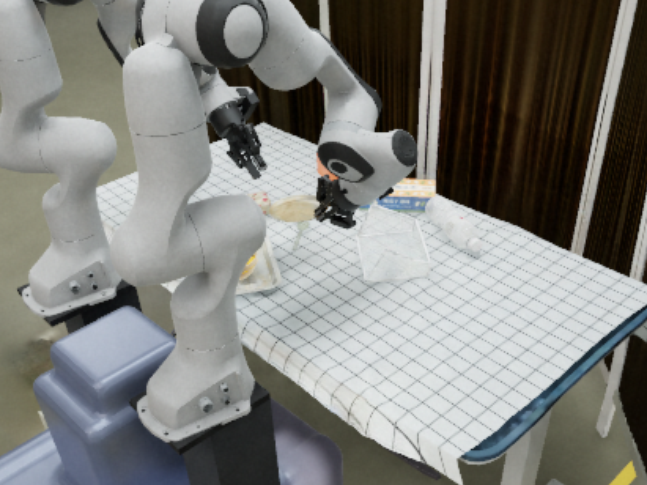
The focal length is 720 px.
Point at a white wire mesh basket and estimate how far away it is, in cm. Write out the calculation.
Location: (388, 260)
Endpoints: (357, 245), (423, 238)
Apparent size = √((423 - 357)² + (245 - 238)²) = 66 px
True size ≈ 16.0 cm
Distance = focal length × true size / apparent size = 720 × 16.0 / 66 = 174.5 cm
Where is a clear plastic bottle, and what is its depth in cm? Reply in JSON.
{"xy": [433, 210], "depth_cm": 180.8}
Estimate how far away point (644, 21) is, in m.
1.806
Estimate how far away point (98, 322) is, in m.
1.517
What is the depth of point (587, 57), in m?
2.017
